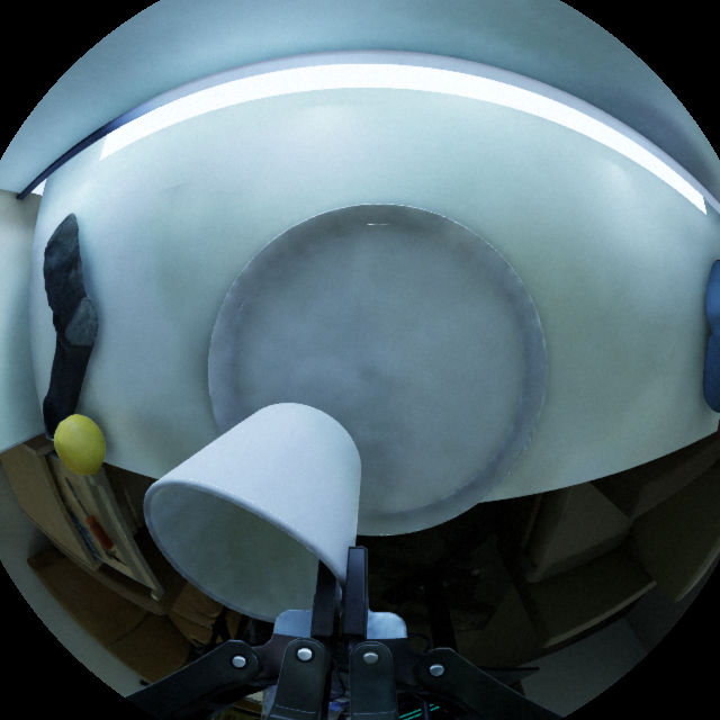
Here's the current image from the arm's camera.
The camera is separated from the dark sock at (71, 320) by 19 centimeters.
Comparing the white mug at (251, 495) and the yellow lemon at (81, 439), the more distant object is the yellow lemon.
Measured point to point, the plate at (356, 289) and the white mug at (251, 495) are 16 centimeters apart.
The dark sock at (71, 320) and the yellow lemon at (81, 439) sit about 13 centimeters from each other.
The vector from the point at (550, 163) to the point at (487, 546) has a length of 157 centimeters.
The depth of the plate at (356, 289) is 20 centimeters.
